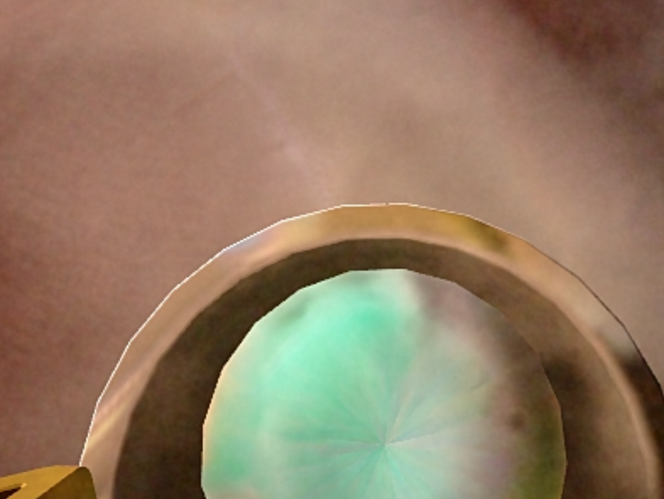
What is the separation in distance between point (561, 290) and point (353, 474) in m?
0.068

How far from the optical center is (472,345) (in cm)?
8.7

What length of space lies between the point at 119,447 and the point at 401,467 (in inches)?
2.83

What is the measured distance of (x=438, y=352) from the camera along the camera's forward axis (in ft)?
0.283

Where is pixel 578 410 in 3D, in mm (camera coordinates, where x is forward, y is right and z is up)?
(150, 65, -42)

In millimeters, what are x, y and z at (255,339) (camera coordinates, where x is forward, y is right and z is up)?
(95, -11, -14)

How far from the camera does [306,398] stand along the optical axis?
8.6cm

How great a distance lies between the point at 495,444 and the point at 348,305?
0.097 ft

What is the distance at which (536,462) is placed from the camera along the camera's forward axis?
0.083 metres

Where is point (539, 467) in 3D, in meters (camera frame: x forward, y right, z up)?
(0.083, 0.030, -0.032)

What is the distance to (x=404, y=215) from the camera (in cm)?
13.6

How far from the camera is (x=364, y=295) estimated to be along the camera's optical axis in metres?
0.093

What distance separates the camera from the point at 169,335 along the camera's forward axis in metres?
0.135

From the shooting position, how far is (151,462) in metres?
0.144

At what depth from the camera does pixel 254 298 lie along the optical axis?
0.150 meters

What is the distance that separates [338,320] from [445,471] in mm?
26
